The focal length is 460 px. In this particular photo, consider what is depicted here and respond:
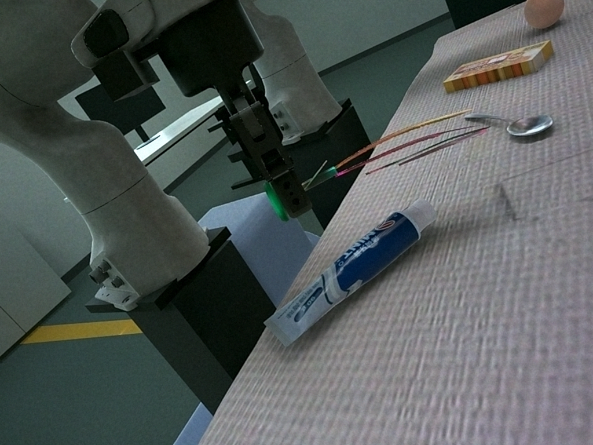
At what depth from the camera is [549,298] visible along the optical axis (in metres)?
0.312

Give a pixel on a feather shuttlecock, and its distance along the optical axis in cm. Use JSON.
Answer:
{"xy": [306, 186], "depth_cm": 40.6}

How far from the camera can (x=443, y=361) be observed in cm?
31.1

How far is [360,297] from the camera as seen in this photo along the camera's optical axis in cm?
41.8

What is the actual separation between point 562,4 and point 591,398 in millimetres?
762

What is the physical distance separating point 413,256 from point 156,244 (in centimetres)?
36.3

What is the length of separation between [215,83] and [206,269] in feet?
1.249

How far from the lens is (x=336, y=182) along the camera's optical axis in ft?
3.341

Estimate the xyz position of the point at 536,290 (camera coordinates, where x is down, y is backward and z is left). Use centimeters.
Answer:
(4.7, -32.3, -16.9)

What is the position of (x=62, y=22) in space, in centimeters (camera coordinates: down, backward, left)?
(-22.2, -50.9, 25.9)

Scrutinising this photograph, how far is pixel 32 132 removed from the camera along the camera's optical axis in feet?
1.884

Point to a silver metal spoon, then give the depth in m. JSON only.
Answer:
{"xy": [524, 123], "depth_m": 0.534}

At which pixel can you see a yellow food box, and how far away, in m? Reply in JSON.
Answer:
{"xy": [504, 66], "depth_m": 0.688}

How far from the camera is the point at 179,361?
2.400ft

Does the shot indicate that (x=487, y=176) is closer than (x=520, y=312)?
No

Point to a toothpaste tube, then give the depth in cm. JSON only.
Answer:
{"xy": [352, 267], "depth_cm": 41.0}

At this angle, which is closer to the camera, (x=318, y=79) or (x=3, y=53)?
(x=3, y=53)

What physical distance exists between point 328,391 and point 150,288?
1.239 feet

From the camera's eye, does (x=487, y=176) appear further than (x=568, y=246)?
Yes

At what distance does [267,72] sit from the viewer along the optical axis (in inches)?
37.53

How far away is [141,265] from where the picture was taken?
63.1cm
